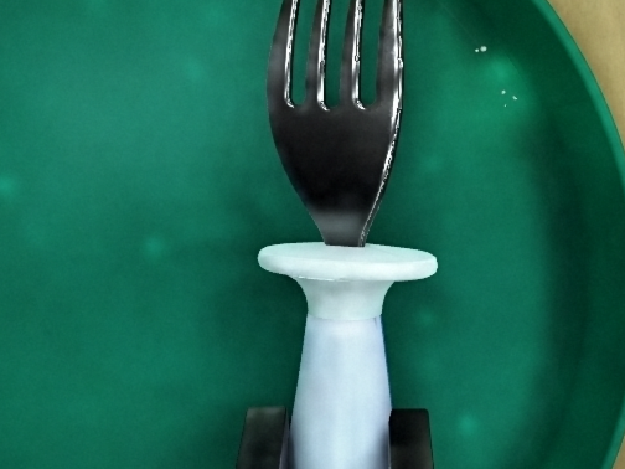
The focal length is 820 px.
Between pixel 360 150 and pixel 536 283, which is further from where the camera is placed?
pixel 536 283

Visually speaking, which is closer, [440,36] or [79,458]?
[440,36]

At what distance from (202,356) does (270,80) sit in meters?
0.065

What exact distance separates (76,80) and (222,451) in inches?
3.24

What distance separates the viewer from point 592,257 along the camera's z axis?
160 millimetres

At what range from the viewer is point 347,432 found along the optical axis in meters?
0.141

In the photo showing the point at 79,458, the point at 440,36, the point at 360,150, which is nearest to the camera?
the point at 360,150

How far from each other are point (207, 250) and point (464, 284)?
0.053 m

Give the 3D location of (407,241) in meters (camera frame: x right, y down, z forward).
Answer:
(0.019, 0.001, 0.167)

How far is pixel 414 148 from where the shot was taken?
0.164 metres

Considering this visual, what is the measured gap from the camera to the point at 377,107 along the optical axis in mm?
131

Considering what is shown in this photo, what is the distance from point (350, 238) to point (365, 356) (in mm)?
20

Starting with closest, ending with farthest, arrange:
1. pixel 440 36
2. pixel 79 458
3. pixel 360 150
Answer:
pixel 360 150
pixel 440 36
pixel 79 458

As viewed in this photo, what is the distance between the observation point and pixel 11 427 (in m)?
0.180

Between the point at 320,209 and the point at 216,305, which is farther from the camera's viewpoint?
the point at 216,305

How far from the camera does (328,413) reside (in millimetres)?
142

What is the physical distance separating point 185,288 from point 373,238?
0.132 feet

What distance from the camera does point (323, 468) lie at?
0.142 meters

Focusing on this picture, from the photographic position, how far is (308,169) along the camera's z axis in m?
0.139

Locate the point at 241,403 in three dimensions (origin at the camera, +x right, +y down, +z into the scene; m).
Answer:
(-0.015, 0.036, 0.176)

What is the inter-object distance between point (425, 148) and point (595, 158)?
0.109 feet

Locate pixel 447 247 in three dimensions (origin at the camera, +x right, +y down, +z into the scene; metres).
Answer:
(0.028, 0.003, 0.167)

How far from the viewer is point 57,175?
0.169 meters
